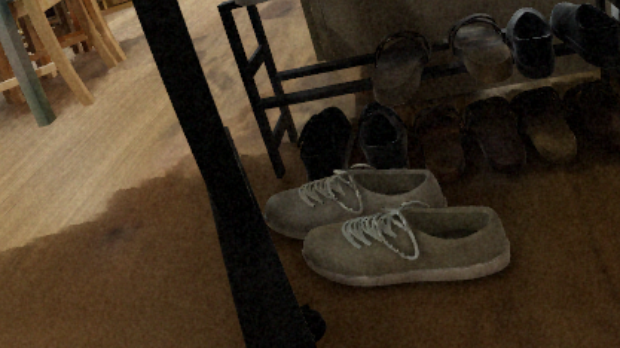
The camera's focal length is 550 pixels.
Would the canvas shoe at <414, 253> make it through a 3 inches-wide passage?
no
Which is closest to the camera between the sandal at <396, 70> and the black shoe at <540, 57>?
black shoe
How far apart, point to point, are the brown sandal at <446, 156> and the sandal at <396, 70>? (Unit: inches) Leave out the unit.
6.4
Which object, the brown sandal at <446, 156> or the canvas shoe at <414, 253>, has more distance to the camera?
brown sandal
